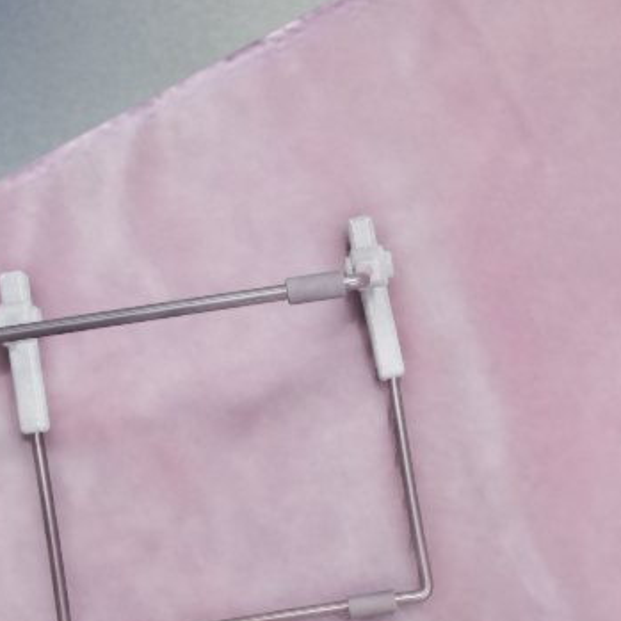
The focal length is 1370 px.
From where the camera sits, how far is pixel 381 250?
0.547 meters

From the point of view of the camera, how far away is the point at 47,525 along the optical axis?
548 millimetres

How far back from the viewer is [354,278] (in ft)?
1.470

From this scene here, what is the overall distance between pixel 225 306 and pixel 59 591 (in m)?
0.163

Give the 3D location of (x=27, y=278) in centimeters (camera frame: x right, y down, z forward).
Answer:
(-11.6, -1.3, 56.7)

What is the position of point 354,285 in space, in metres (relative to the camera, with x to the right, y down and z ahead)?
(0.015, -0.008, 0.448)

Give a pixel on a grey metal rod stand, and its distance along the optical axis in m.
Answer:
(363, 262), 0.522 m

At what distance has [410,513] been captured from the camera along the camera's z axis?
54.2cm

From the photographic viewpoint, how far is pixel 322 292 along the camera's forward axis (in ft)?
1.464

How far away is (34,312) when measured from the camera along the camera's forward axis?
553mm

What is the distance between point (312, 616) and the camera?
21.19 inches

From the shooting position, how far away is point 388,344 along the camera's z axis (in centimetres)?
54.7
